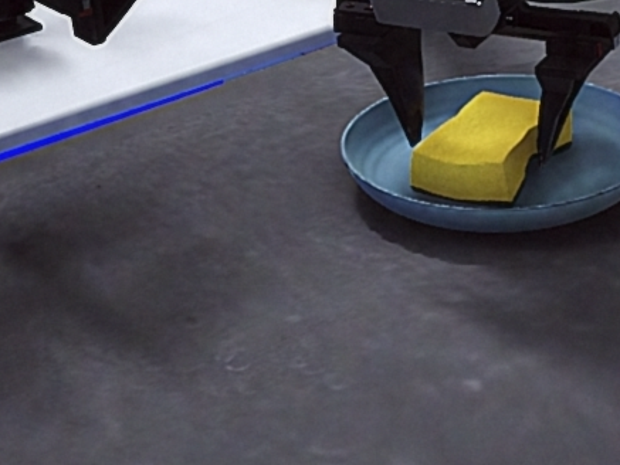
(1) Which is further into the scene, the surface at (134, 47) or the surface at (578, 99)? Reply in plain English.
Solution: Comparing the surface at (134, 47) with the surface at (578, 99), the object at greater depth is the surface at (134, 47).
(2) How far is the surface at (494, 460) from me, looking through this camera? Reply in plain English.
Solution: The camera's distance to the surface at (494, 460) comes out to 62.4 centimetres.
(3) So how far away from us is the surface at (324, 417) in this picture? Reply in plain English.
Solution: The surface at (324, 417) lies at roughly 66.5 centimetres from the camera.
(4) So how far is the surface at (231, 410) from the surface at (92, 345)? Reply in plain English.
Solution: A straight line from the surface at (231, 410) to the surface at (92, 345) would be 10.2 centimetres long.
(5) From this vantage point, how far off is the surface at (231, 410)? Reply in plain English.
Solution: From the lens, the surface at (231, 410) is about 67.7 centimetres away.
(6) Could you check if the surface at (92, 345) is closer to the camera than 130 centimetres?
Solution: yep
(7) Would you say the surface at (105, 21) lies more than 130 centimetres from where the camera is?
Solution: nope
